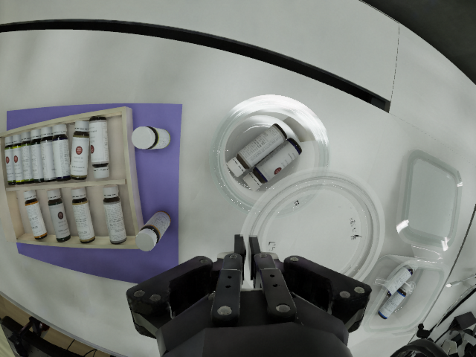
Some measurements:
- What move in the plane perpendicular to the gripper's axis makes the tool tip face the blue banded white vial at (275, 163) head-on? Report lengths in inches. Reply in plain English.
- 1.4 inches right and 2.3 inches up in the end effector's frame.
- What's the forward offset of the white vial at (36, 178) from the fingertips along the tool axis? Report lengths in inches. Tell me briefly.
- Estimated 3.0 inches.
- How much do the fingers need to go left or right to get in line with the white vial at (36, 178)? Report lengths in inches. Tell me briefly.
- 11.7 inches left or so.
